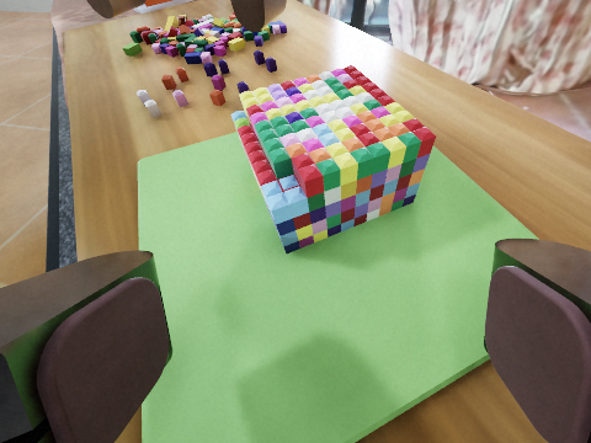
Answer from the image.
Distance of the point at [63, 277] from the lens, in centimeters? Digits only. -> 7.1
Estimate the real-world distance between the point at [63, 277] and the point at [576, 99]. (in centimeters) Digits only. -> 158.7
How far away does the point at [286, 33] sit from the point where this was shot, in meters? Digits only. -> 0.337
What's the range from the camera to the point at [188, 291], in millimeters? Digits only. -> 134
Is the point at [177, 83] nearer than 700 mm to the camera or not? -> Yes
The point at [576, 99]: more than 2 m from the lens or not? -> No
